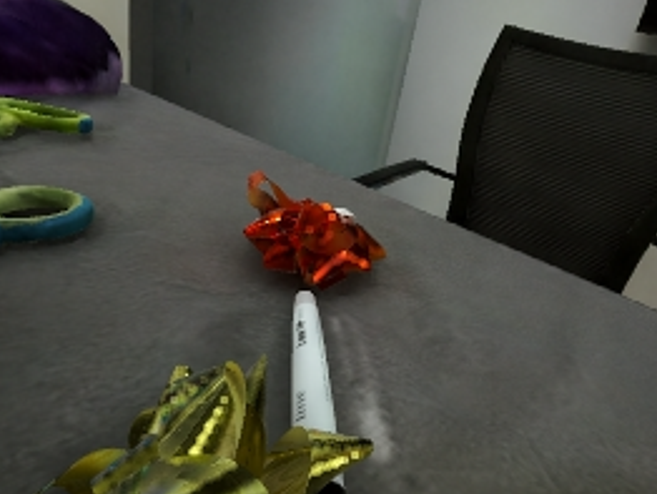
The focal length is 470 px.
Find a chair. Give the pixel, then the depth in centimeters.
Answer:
[613,151], 84.7 centimeters

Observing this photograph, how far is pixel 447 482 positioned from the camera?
0.125 metres

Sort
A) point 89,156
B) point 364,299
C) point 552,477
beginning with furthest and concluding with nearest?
point 89,156
point 364,299
point 552,477

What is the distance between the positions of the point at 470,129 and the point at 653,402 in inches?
34.30

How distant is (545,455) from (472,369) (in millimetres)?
42

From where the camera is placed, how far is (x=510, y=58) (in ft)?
3.141

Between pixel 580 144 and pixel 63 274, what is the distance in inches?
36.61

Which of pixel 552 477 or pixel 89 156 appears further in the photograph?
pixel 89 156

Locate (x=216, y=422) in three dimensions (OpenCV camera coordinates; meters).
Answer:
(-0.015, 0.025, 0.067)

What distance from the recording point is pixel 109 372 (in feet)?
0.477

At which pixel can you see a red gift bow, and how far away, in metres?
(314, 239), 0.196 metres

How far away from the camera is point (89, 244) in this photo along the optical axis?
8.59 inches

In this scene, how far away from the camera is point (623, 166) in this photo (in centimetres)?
83.6

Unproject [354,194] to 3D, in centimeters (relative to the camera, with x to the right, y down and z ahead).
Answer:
(2.3, -3.9, 36.3)

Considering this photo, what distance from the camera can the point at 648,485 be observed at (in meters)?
0.134

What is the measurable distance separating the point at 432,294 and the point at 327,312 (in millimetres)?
60

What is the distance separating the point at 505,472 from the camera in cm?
13.1

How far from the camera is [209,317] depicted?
0.561 feet
